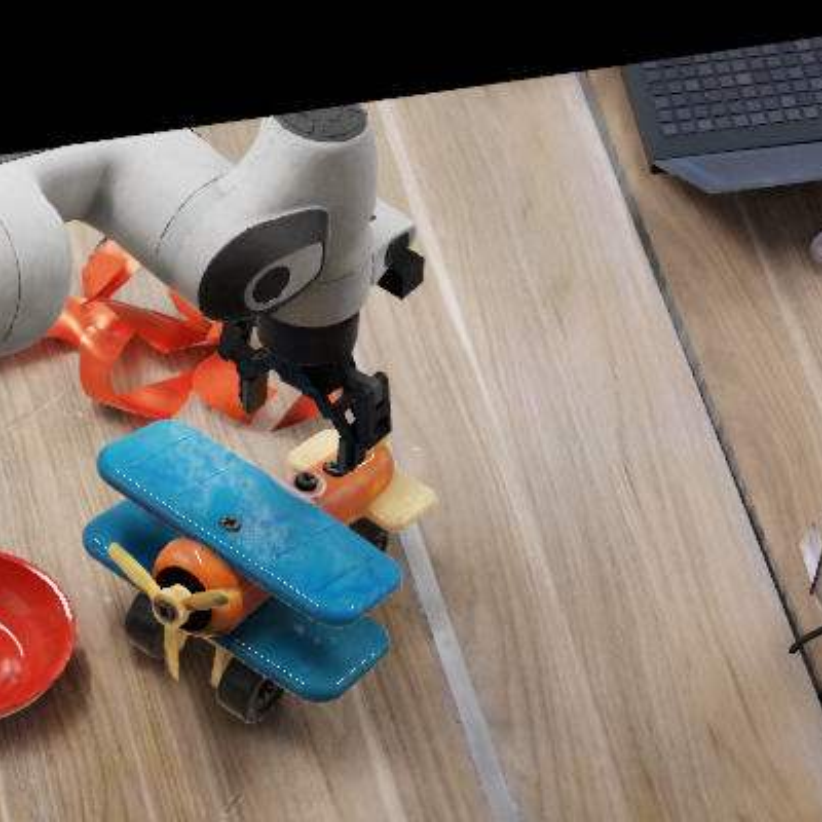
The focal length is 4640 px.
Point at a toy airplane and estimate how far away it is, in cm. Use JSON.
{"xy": [202, 559], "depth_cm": 342.1}
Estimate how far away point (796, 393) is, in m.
3.799
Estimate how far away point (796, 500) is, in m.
3.720
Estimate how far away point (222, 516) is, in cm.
344.6
